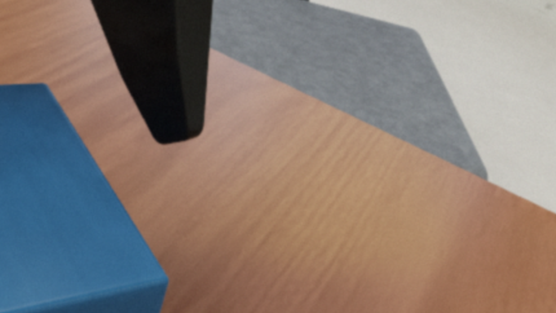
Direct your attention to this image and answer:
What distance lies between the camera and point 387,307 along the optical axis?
0.24 metres

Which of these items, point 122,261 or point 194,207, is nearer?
point 122,261

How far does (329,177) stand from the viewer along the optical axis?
11.48 inches

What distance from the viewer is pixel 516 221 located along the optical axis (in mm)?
304

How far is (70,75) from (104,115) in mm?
28

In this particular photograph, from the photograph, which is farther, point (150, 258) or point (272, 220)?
point (272, 220)

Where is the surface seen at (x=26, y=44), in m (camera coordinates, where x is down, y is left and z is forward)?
(-0.044, 0.099, 0.310)

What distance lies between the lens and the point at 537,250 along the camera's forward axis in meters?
0.29

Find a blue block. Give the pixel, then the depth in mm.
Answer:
(14, 263), 116 mm

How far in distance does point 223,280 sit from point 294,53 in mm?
895

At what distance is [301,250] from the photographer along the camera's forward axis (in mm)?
251

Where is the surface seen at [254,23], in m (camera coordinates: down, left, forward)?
(-0.197, 0.035, 1.149)

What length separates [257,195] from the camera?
269mm

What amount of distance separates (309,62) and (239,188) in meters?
0.84

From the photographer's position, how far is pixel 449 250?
274 millimetres

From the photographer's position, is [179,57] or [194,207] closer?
[179,57]

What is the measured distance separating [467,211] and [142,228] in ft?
0.43

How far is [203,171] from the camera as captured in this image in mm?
273
